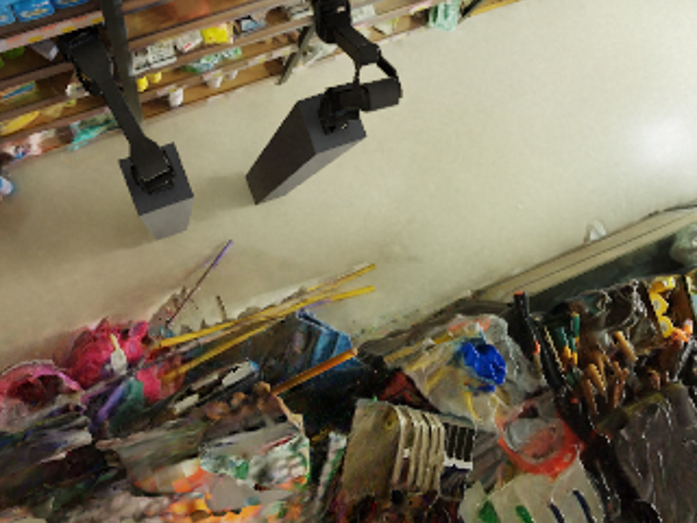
**Question:** What is the direct line distance between the point at x=35, y=88 and the point at x=443, y=325, in m? Leave out the unit.
**Answer:** 1.55

**Question:** Tell me how far into the scene the point at x=460, y=354 sits, measured from the camera. (in m) Leave out the unit.
**Answer:** 2.26

**Question:** The point at x=467, y=369 or the point at x=373, y=149, farther from camera?
**Answer:** point at x=373, y=149

**Question:** depth of the point at x=201, y=216
(in m) Leave out the unit.
**Answer:** 2.91

**Question:** Find the depth of the point at x=443, y=325. (in m) Leave out the unit.
**Answer:** 2.38

**Question:** How far is the point at x=201, y=216 away from the point at x=467, y=369, in m? Leave out the unit.
**Answer:** 1.35

**Question:** Where along the depth axis is the point at x=35, y=88, counting from the camera, in m? Leave out the unit.
**Answer:** 2.01

